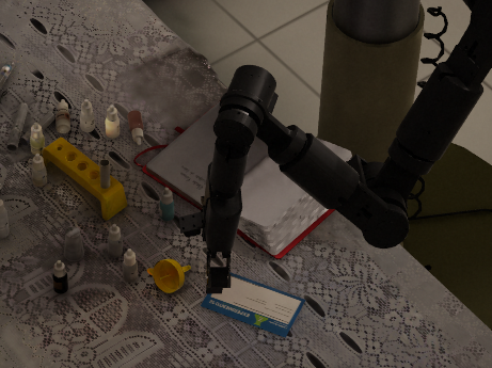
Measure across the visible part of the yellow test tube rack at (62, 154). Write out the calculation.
Real span ≈ 16.2 cm
Edge pixels: (49, 144), (121, 209)
Span in the image = √((121 − 49)² + (209 − 144)²) = 97 px
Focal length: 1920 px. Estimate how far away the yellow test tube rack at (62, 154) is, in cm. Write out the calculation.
Depth = focal length × real span ÷ span in the image = 1920 × 16.2 ÷ 97 = 320.7 cm
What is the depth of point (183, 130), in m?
3.181
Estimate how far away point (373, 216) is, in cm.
265.3
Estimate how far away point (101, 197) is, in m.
3.037
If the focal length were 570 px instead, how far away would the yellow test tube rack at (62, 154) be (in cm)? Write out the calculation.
Depth = focal length × real span ÷ span in the image = 570 × 16.2 ÷ 97 = 95.2 cm
